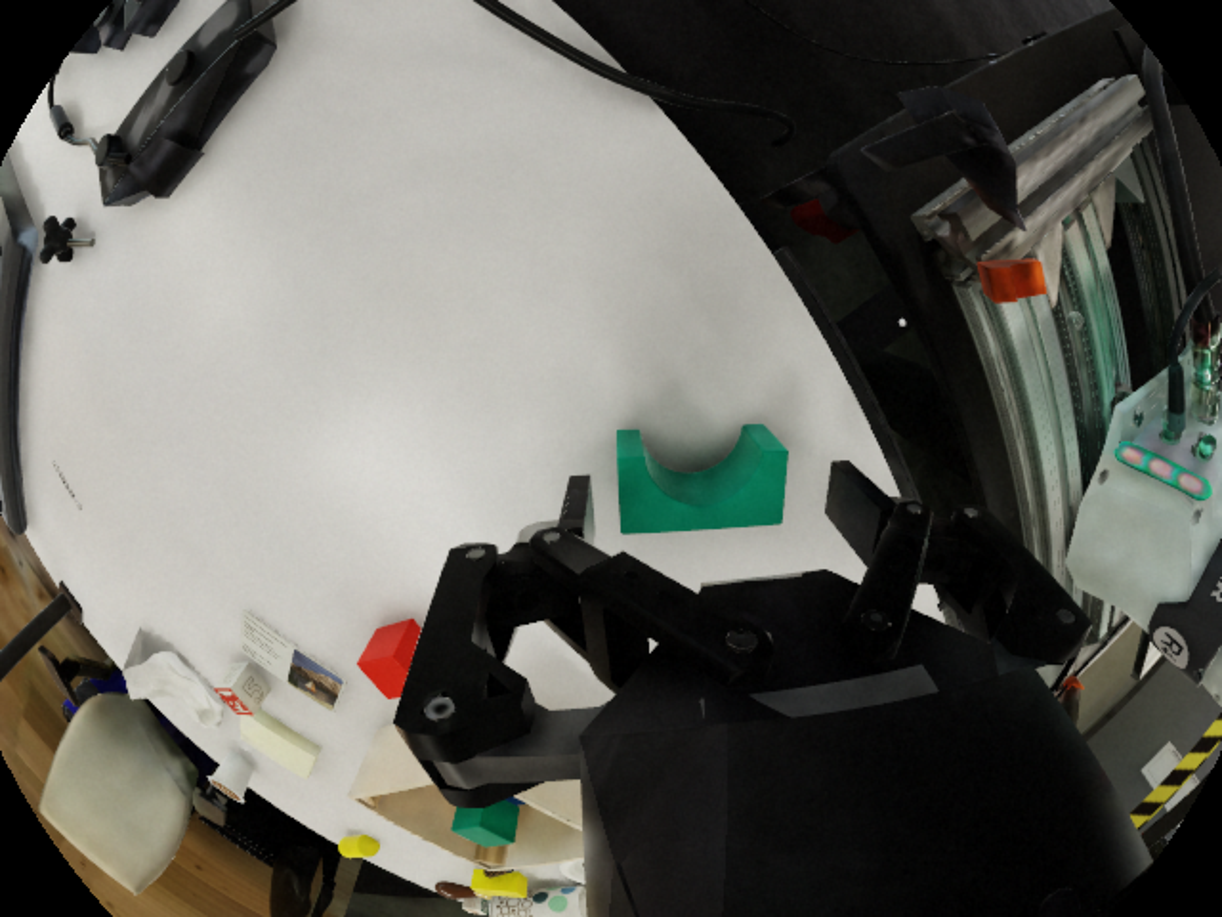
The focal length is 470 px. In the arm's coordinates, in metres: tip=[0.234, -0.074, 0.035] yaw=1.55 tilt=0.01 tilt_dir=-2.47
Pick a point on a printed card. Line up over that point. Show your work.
Printed card: at (283, 665)
Spot straight below the gripper: (700, 458)
Error right in the image ≈ -0.274 m
Error up in the image ≈ -0.140 m
Image right, in the arm's axes = (cos(yaw), sin(yaw)) = (cos(1.55), sin(1.55)) = (0.021, 1.000)
Image up, in the arm's axes = (-sin(yaw), cos(yaw)) = (-1.000, 0.021)
Move = error right * image right + error up * image up = -0.274 * (0.021, 1.000) + (-0.140) * (-1.000, 0.021) = (0.134, -0.277) m
Target = tip + move = (0.234, -0.074) + (0.134, -0.277) = (0.368, -0.351) m
Length of the move = sqrt(0.134^2 + (-0.277)^2) = 0.308 m
Lined up already (within 0.02 m)? 0.308 >= 0.02, so no
